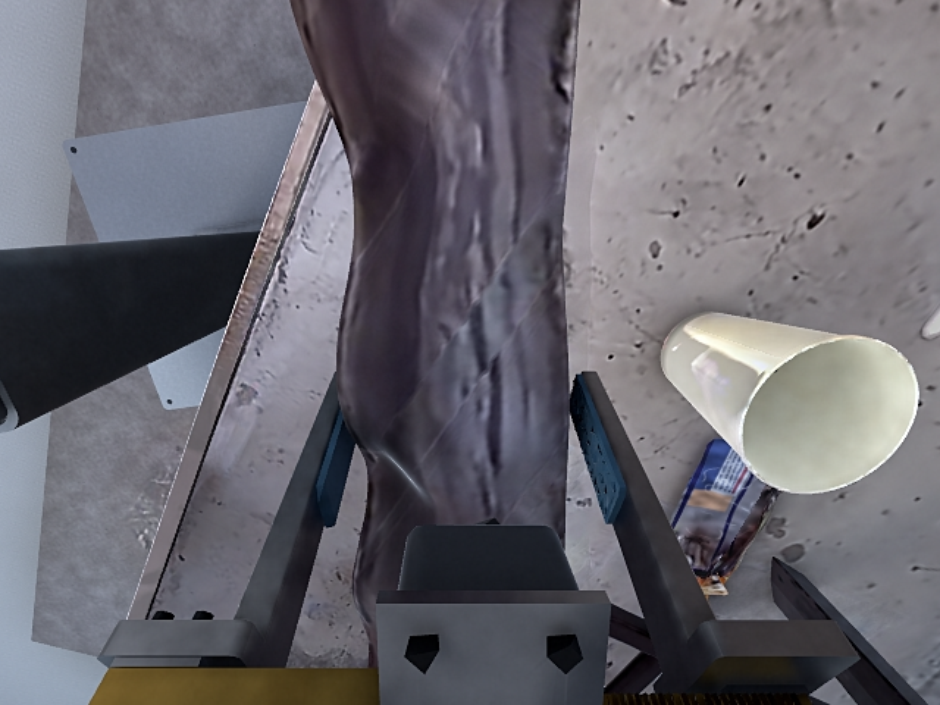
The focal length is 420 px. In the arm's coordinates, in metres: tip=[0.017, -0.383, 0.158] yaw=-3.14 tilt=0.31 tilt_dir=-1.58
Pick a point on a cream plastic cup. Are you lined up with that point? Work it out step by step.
Cream plastic cup: pixel (721, 362)
Going straight down, the gripper lands at: (459, 313)
Offset right in the picture ~ 0.143 m
Offset up in the picture ~ -0.010 m
Picture right, in the arm's axes = (cos(yaw), sin(yaw)) = (cos(-3.14), sin(-3.14)) = (-1.000, -0.002)
Picture up, in the arm's axes = (-sin(yaw), cos(yaw)) = (0.002, -1.000)
Move = offset right * picture right + offset up * picture up = 0.143 * (-1.000, -0.002) + (-0.010) * (0.002, -1.000) = (-0.143, 0.010) m
Target = tip + move = (0.017, -0.383) + (-0.143, 0.010) = (-0.126, -0.373) m
Distance to move = sqrt((-0.143)**2 + 0.010**2) = 0.143 m
Lined up (within 0.02 m)? 0.143 >= 0.02, so no
